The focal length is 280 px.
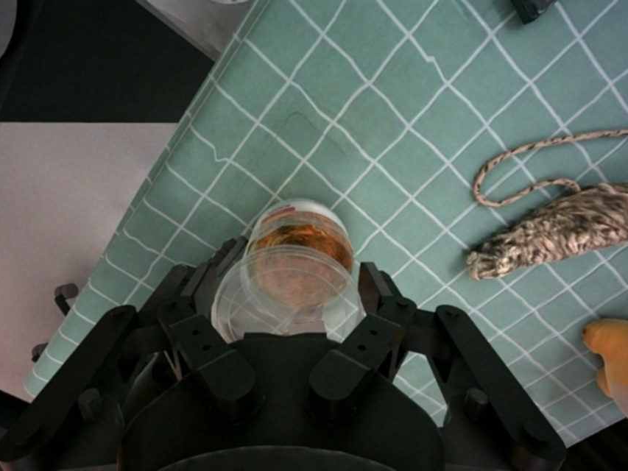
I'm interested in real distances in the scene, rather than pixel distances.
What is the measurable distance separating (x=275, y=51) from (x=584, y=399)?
503 mm

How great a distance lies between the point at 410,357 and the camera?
31.8 cm

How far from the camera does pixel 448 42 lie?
207 millimetres

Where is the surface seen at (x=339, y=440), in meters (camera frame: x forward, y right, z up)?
(0.069, 0.006, -0.050)

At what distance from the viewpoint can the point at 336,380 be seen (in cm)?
7.4

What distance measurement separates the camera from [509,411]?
0.078m

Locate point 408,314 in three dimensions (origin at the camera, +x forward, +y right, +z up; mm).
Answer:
(115, 37, -32)

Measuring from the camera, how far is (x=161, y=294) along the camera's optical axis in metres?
0.190

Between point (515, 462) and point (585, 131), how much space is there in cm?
27.2

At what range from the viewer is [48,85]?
8.81 inches

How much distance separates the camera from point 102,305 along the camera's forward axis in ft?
0.881

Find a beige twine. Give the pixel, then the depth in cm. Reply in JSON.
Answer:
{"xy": [501, 157], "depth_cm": 23.6}

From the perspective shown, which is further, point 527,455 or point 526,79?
point 526,79

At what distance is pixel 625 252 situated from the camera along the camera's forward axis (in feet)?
0.931

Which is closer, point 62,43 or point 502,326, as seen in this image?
point 62,43

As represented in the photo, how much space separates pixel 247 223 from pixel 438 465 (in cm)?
21.2

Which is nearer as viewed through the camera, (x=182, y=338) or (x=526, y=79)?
(x=182, y=338)

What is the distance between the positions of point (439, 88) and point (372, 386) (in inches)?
8.68
